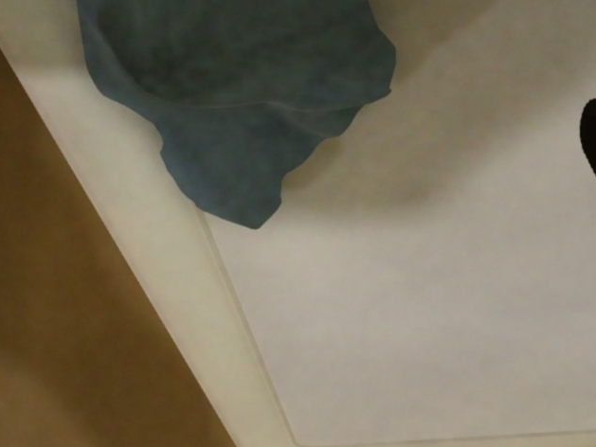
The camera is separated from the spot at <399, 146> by 233 mm.
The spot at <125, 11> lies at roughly 132 mm from the camera.
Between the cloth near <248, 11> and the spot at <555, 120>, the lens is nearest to the cloth near <248, 11>.
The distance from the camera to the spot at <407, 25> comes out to 194 mm.
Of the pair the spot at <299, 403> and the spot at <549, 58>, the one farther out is the spot at <299, 403>.
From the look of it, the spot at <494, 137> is 231 mm from the camera.
